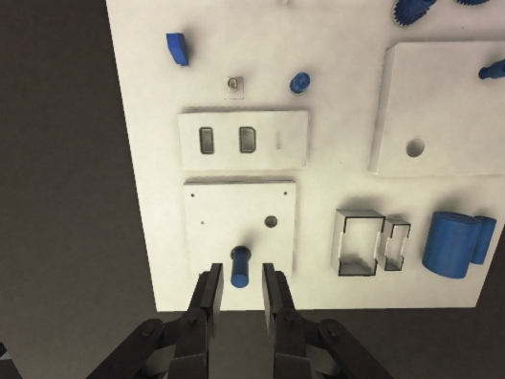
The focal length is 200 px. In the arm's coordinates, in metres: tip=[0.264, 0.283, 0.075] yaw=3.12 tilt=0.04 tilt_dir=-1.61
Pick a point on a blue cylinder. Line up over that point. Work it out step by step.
Blue cylinder: at (239, 274)
Spot straight below the gripper: (243, 229)
Error right in the image ≈ -0.004 m
Error up in the image ≈ -0.022 m
Image right, in the arm's axes = (cos(yaw), sin(yaw)) = (cos(3.12), sin(3.12)) = (-1.000, 0.022)
Image up, in the arm's axes = (-sin(yaw), cos(yaw)) = (-0.022, -1.000)
Move = error right × image right + error up × image up = -0.004 × (-1.000, 0.022) + (-0.022) × (-0.022, -1.000) = (0.004, 0.022) m
Goal = tip + move = (0.264, 0.283) + (0.004, 0.022) = (0.268, 0.305) m
Distance to move = √(0.004² + 0.022²) = 0.022 m
Lined up before moving (within 0.02 m)? 0.022 ≥ 0.02, so no
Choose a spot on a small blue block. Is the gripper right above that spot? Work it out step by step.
Small blue block: at (179, 45)
Spot straight below the gripper: (243, 229)
Error right in the image ≈ -0.047 m
Error up in the image ≈ 0.156 m
Image right, in the arm's axes = (cos(yaw), sin(yaw)) = (cos(3.12), sin(3.12)) = (-1.000, 0.022)
Image up, in the arm's axes = (-sin(yaw), cos(yaw)) = (-0.022, -1.000)
Move = error right × image right + error up × image up = -0.047 × (-1.000, 0.022) + 0.156 × (-0.022, -1.000) = (0.044, -0.157) m
Goal = tip + move = (0.264, 0.283) + (0.044, -0.157) = (0.308, 0.126) m
Distance to move = √(0.044² + (-0.157)²) = 0.163 m
Lined up (within 0.02 m)? 0.163 ≥ 0.02, so no
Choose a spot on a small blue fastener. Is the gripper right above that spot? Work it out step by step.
Small blue fastener: at (495, 68)
Spot straight below the gripper: (243, 229)
Error right in the image ≈ 0.191 m
Error up in the image ≈ 0.141 m
Image right, in the arm's axes = (cos(yaw), sin(yaw)) = (cos(3.12), sin(3.12)) = (-1.000, 0.022)
Image up, in the arm's axes = (-sin(yaw), cos(yaw)) = (-0.022, -1.000)
Move = error right × image right + error up × image up = 0.191 × (-1.000, 0.022) + 0.141 × (-0.022, -1.000) = (-0.194, -0.137) m
Goal = tip + move = (0.264, 0.283) + (-0.194, -0.137) = (0.070, 0.146) m
Distance to move = √((-0.194)² + (-0.137)²) = 0.237 m
Lined up (within 0.02 m)? 0.237 ≥ 0.02, so no
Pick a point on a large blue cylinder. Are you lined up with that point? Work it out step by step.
Large blue cylinder: at (452, 256)
Spot straight below the gripper: (243, 229)
Error right in the image ≈ 0.196 m
Error up in the image ≈ -0.017 m
Image right, in the arm's axes = (cos(yaw), sin(yaw)) = (cos(3.12), sin(3.12)) = (-1.000, 0.022)
Image up, in the arm's axes = (-sin(yaw), cos(yaw)) = (-0.022, -1.000)
Move = error right × image right + error up × image up = 0.196 × (-1.000, 0.022) + (-0.017) × (-0.022, -1.000) = (-0.196, 0.021) m
Goal = tip + move = (0.264, 0.283) + (-0.196, 0.021) = (0.068, 0.304) m
Distance to move = √((-0.196)² + 0.021²) = 0.197 m
Lined up (within 0.02 m)? 0.197 ≥ 0.02, so no
